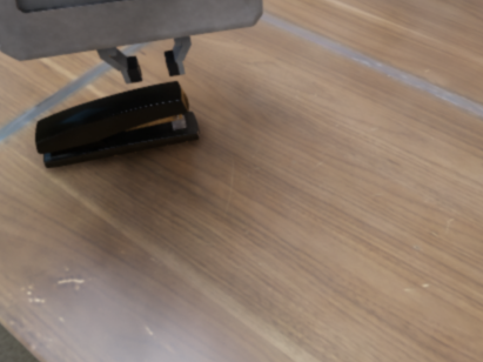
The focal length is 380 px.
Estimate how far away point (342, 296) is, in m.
0.326
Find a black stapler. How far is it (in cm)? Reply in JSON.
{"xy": [116, 115], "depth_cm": 36.1}
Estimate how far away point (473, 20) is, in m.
0.570
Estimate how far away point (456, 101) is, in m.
0.469
